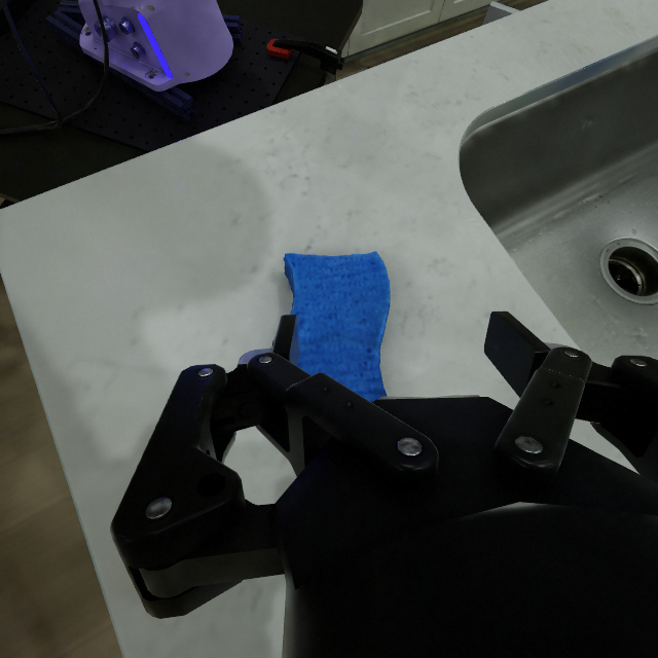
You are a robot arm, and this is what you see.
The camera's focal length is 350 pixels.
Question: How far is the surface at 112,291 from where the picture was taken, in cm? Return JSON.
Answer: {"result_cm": 25.5}

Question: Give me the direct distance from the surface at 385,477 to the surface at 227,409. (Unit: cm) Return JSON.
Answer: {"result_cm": 5.8}

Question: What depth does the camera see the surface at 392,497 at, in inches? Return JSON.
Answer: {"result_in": 2.7}

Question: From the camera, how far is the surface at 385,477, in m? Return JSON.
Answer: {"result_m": 0.074}

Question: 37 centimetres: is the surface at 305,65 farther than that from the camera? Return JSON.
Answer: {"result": true}

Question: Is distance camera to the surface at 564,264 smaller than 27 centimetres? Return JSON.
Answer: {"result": false}

